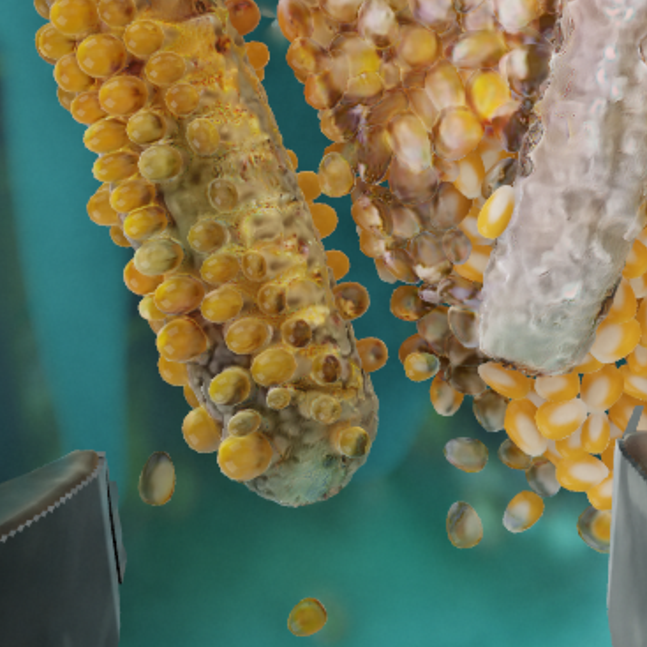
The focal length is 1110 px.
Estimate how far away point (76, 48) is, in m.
0.208
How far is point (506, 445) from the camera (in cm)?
24.8
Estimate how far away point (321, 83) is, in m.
0.217
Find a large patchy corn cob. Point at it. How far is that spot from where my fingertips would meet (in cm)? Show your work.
Where the fingertips would meet: pixel (366, 502), depth ≈ 9.7 cm
Large patchy corn cob: pixel (201, 122), depth ≈ 20.1 cm
Forward = object depth - fingertip depth = 20.1 - 9.7 = 10.4 cm
Right of the fingertips ≈ -3.6 cm
Down from the fingertips ≈ -5.3 cm
Total distance = √(forward² + right² + down²) = √(10.4² + (-3.6)² + (-5.3)²) = 12.2 cm
